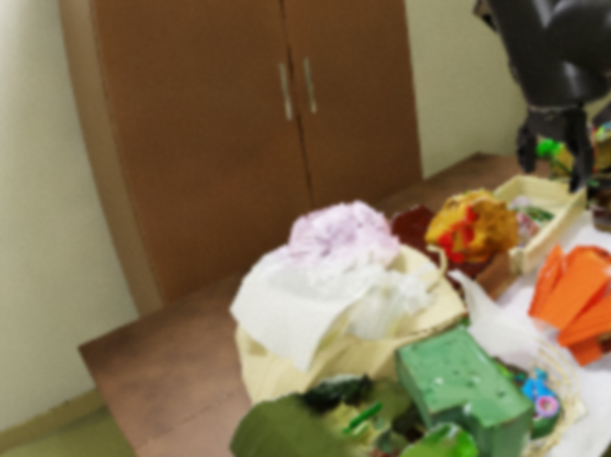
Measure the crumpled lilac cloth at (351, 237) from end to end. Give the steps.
Actual size ≈ 17.4 cm
Opposite edges: (291, 252), (388, 229)
Size in pixels = √((388 − 291)² + (252 − 229)²) = 100 px
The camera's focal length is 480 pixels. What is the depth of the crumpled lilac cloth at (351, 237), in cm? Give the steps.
Distance = focal length × actual size / size in pixels = 480 × 17.4 / 100 = 83.5 cm
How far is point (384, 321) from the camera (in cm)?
63.7
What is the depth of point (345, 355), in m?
0.623
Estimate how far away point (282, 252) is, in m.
0.767
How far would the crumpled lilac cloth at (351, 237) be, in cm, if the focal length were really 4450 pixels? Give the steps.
Distance = focal length × actual size / size in pixels = 4450 × 17.4 / 100 = 774.3 cm
